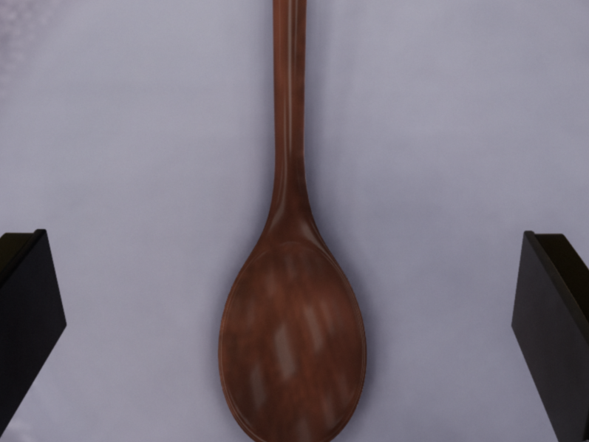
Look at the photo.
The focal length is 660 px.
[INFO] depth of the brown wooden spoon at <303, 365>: 8 in
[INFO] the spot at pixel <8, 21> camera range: 8 in
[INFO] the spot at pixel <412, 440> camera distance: 8 in
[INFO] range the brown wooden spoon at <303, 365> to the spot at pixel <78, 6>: 5 in
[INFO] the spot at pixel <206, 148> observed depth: 8 in
